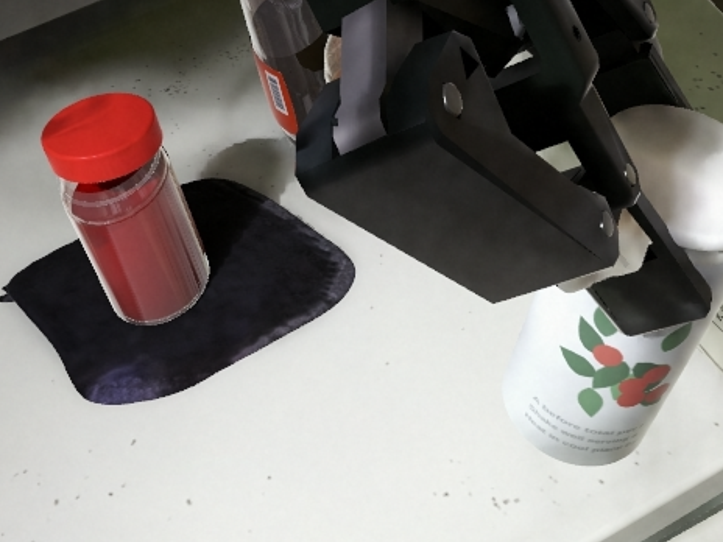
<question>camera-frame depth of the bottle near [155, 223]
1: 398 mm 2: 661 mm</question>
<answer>2</answer>
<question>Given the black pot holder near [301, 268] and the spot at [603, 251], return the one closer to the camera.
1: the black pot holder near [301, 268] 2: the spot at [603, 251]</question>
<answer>2</answer>
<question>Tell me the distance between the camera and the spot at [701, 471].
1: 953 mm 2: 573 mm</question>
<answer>2</answer>
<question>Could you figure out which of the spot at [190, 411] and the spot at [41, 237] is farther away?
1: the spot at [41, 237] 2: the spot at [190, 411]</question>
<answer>1</answer>
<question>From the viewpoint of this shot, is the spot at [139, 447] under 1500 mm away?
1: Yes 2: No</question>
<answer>1</answer>
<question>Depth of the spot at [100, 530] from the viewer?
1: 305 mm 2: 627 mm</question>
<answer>2</answer>
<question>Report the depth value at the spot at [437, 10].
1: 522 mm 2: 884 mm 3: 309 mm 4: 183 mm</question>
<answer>4</answer>
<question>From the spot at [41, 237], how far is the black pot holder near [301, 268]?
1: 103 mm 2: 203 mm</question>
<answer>2</answer>
